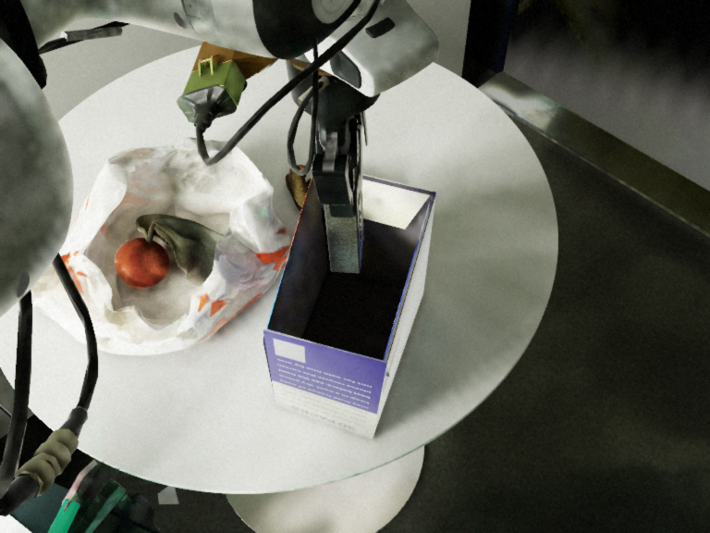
**Along the viewing direction, how far away is the red round fruit located at [145, 266]?**
0.96 meters

**Estimate the distance from the camera to the spot at pixel [329, 193].**
0.57 meters

**The spot at pixel [528, 526] and the spot at pixel [184, 337]: which of them is farther from the lens?**
the spot at pixel [528, 526]

